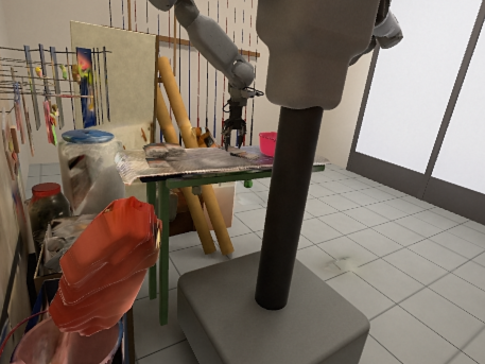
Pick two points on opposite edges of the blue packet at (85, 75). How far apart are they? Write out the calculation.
Actual size ≈ 22.4 cm
Edges: (83, 47), (90, 127)
Size in the image = √((90 − 83)² + (127 − 47)²) = 80 px
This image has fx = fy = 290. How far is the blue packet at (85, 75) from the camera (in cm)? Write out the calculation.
Depth = focal length × actual size / size in the image = 290 × 22.4 / 80 = 81.2 cm
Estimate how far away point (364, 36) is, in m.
0.79
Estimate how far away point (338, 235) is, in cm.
221.1
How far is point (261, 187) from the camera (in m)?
2.97
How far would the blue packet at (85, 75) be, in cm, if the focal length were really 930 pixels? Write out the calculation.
Depth = focal length × actual size / size in the image = 930 × 22.4 / 80 = 260.4 cm
